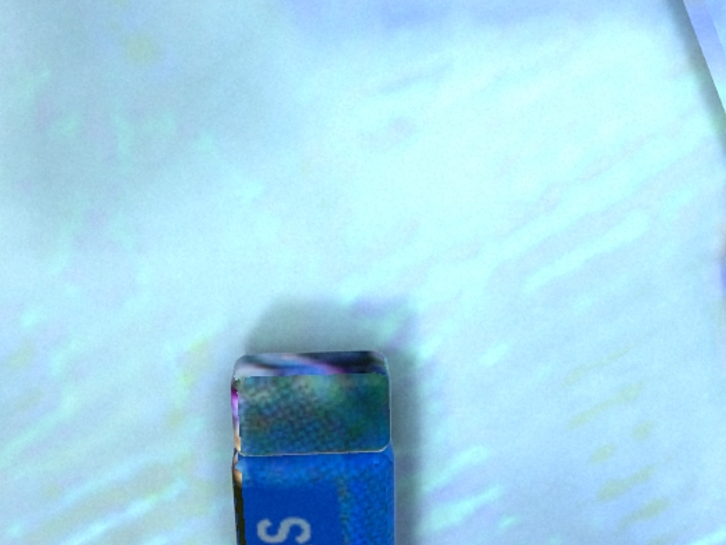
Operator: depth check: the surface at column 6, row 29 vs the surface at column 516, row 464, which is farther
Robot: Farther: the surface at column 516, row 464
Operator: Camera-to-surface at column 444, row 325 range?
Robot: Estimated at 12.8 centimetres.
Operator: what depth is the blue lighter at pixel column 327, row 419 at
Robot: The blue lighter at pixel column 327, row 419 sits about 12.1 centimetres away.
